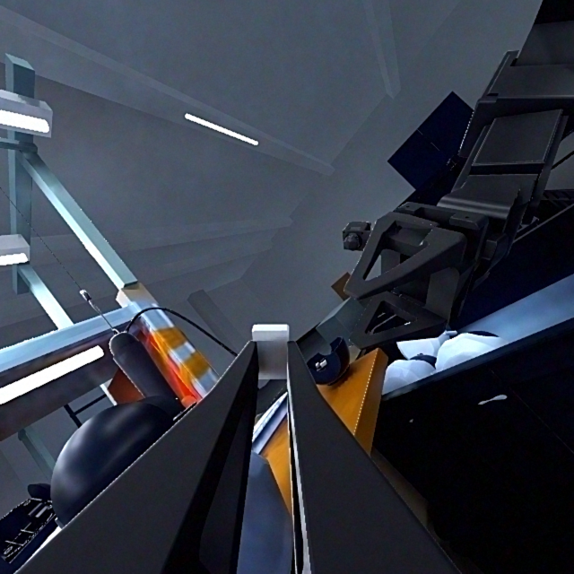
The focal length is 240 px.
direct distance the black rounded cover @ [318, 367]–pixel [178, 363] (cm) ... 38
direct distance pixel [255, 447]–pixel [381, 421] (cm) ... 26
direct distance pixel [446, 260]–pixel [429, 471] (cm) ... 56
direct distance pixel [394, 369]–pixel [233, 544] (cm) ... 51
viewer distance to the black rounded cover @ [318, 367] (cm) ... 43
